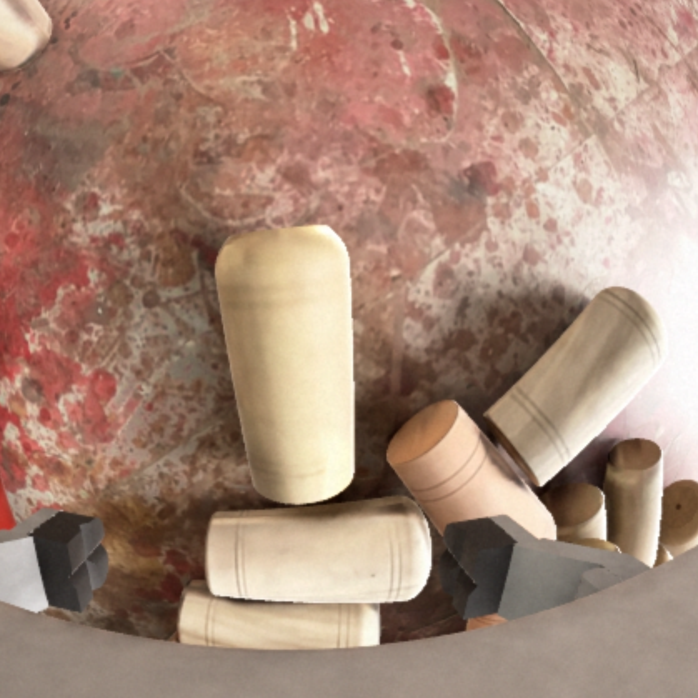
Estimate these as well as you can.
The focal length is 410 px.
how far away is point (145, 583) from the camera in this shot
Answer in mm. About 250 millimeters
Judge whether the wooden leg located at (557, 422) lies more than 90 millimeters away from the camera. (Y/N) Y
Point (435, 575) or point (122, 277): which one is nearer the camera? Point (122, 277)
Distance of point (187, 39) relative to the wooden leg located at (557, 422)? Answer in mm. About 311 millimeters
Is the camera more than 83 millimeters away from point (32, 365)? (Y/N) Y
